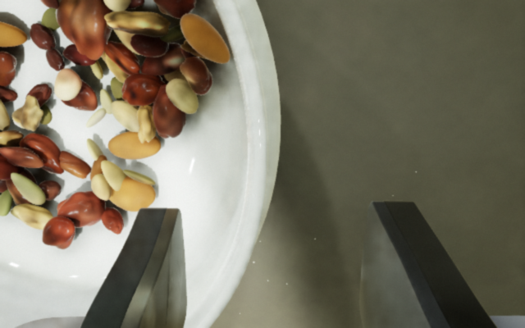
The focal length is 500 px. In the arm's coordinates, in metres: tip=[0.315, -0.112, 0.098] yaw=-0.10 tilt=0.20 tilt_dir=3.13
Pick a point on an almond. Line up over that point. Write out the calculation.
Almond: pixel (130, 142)
Going straight down, the gripper lands at: (322, 119)
Error right in the picture ~ -0.064 m
Error up in the picture ~ -0.006 m
Picture right, in the arm's axes = (cos(yaw), sin(yaw)) = (cos(-0.10), sin(-0.10)) = (0.995, -0.100)
Picture up, in the arm's axes = (-sin(yaw), cos(yaw)) = (0.100, 0.995)
Move = error right * picture right + error up * picture up = -0.064 * (0.995, -0.100) + (-0.006) * (0.100, 0.995) = (-0.064, 0.000) m
Target = tip + move = (0.315, -0.112) + (-0.064, 0.000) = (0.251, -0.112) m
Distance to move = sqrt((-0.064)**2 + 0.000**2) = 0.064 m
Lined up already (within 0.02 m)? 0.064 >= 0.02, so no
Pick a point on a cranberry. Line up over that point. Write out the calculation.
Cranberry: pixel (59, 231)
Going straight down, the gripper lands at: (322, 119)
Error right in the picture ~ -0.089 m
Error up in the picture ~ -0.038 m
Picture right, in the arm's axes = (cos(yaw), sin(yaw)) = (cos(-0.10), sin(-0.10)) = (0.995, -0.100)
Picture up, in the arm's axes = (-sin(yaw), cos(yaw)) = (0.100, 0.995)
Move = error right * picture right + error up * picture up = -0.089 * (0.995, -0.100) + (-0.038) * (0.100, 0.995) = (-0.092, -0.029) m
Target = tip + move = (0.315, -0.112) + (-0.092, -0.029) = (0.223, -0.141) m
Distance to move = sqrt((-0.092)**2 + (-0.029)**2) = 0.096 m
Lined up already (within 0.02 m)? 0.096 >= 0.02, so no
